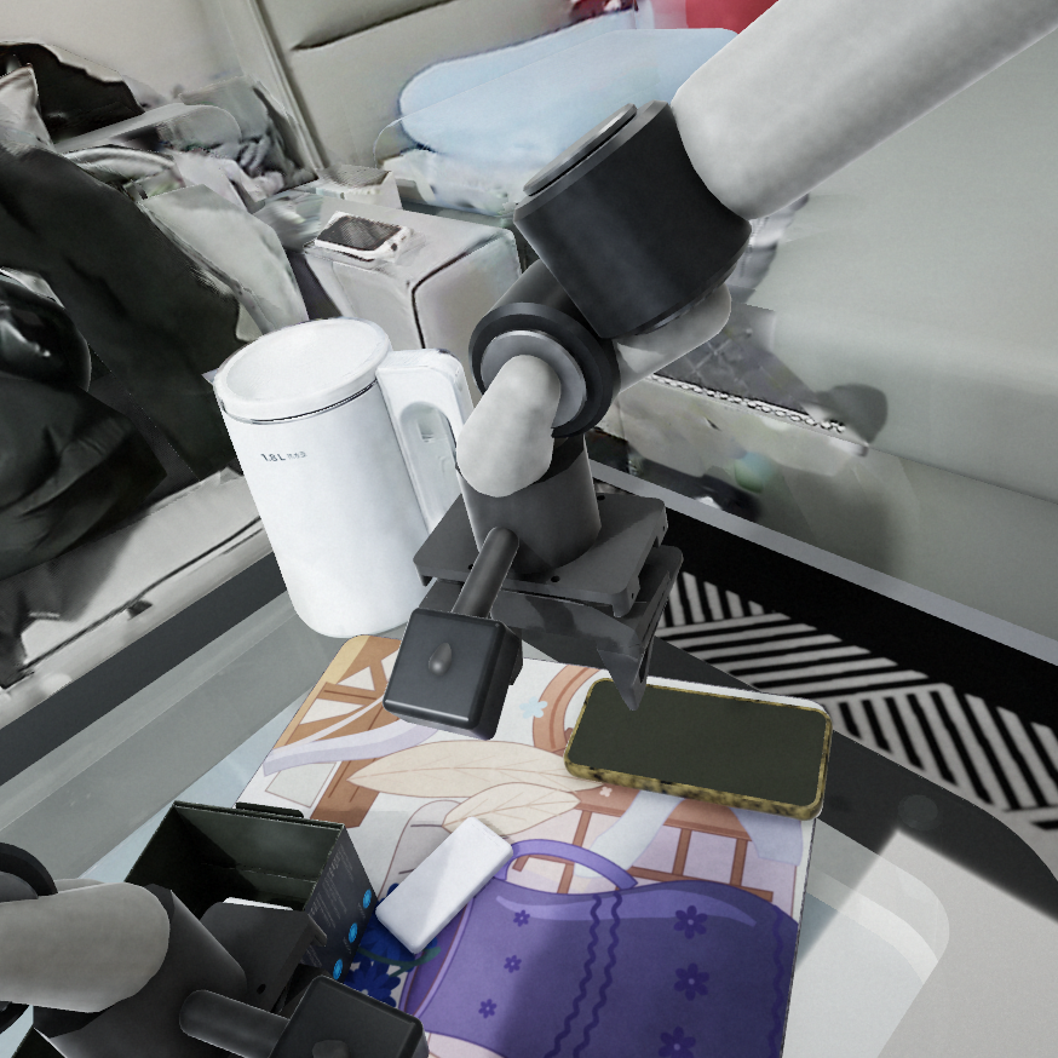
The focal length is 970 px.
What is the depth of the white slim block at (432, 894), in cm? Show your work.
Actual size: about 8.2 cm
Edge pixels: (393, 934), (495, 832)
Size in pixels = sqrt((495 - 393)^2 + (934 - 832)^2) = 144 px
Distance from the camera = focal length * actual size / size in pixels = 970 * 8.2 / 144 = 55.2 cm
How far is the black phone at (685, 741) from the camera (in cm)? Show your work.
Actual size: about 16.1 cm
Edge pixels: (576, 722), (827, 768)
Size in pixels = sqrt((827 - 576)^2 + (768 - 722)^2) = 255 px
Distance from the camera = focal length * actual size / size in pixels = 970 * 16.1 / 255 = 61.2 cm
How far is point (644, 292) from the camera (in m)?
0.311
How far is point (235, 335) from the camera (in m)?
1.099
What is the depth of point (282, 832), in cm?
56.1
